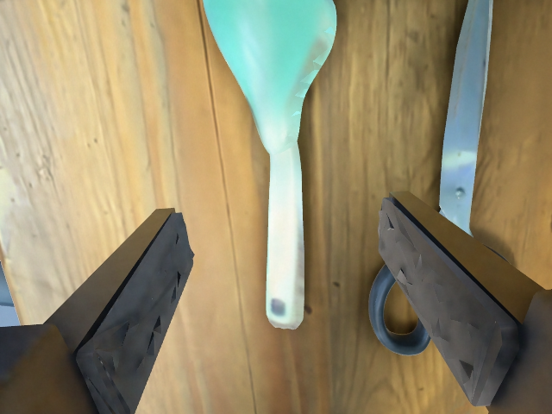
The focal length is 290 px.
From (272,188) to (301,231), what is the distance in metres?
0.02

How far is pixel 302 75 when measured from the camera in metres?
0.10

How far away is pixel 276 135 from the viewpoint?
10.5cm

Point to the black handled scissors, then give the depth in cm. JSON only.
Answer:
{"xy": [462, 175], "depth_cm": 12.2}

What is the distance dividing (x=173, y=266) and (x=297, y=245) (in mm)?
68

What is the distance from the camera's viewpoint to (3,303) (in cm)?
26.1

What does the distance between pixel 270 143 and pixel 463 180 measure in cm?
8.3

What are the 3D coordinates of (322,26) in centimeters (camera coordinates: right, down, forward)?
(1.5, -5.8, 9.3)

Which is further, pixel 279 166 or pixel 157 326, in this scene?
pixel 279 166

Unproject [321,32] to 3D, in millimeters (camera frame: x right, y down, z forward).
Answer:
(15, -56, 94)

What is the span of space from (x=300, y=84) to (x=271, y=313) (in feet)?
0.32

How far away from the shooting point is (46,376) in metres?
0.03

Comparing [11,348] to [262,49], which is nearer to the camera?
[11,348]

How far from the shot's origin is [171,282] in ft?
0.19

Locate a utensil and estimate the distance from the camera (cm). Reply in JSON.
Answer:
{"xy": [279, 48], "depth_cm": 9.6}

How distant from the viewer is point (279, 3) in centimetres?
9.2

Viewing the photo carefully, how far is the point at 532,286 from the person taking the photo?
0.04 meters

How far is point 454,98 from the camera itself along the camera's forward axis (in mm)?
115

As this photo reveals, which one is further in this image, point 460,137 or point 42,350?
point 460,137
